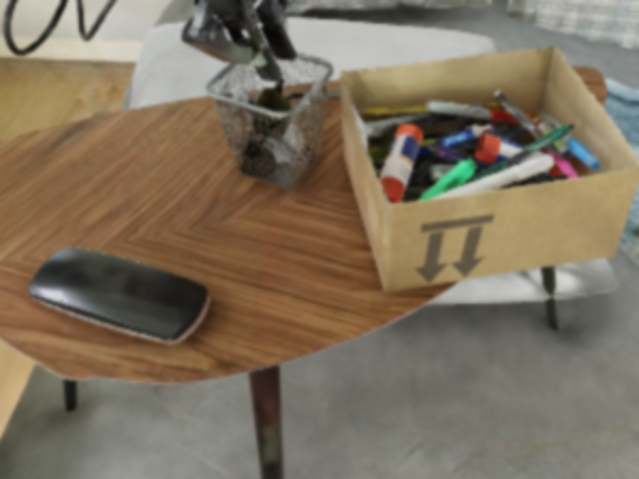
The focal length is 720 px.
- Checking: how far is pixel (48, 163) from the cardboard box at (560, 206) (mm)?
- roughly 542 mm
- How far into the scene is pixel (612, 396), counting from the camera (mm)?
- roughly 1096 mm
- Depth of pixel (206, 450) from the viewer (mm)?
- roughly 1083 mm
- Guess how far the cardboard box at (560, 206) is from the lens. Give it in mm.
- roughly 607 mm
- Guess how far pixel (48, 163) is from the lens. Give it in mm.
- roughly 813 mm
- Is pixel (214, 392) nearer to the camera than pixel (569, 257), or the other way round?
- pixel (569, 257)
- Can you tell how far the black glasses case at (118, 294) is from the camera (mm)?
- roughly 648 mm
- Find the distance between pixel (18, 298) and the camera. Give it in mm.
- roughly 686 mm
